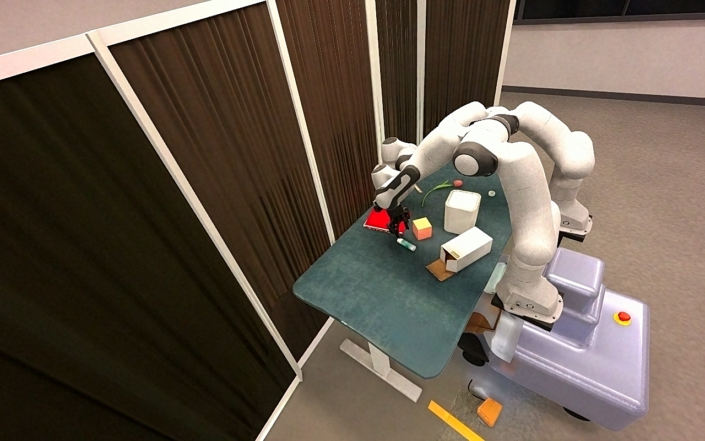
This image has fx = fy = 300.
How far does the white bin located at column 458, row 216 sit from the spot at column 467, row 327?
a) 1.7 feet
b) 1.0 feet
a

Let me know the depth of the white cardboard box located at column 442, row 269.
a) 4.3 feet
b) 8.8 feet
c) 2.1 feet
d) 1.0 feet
a

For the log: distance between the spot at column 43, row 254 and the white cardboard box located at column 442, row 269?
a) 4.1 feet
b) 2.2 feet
a

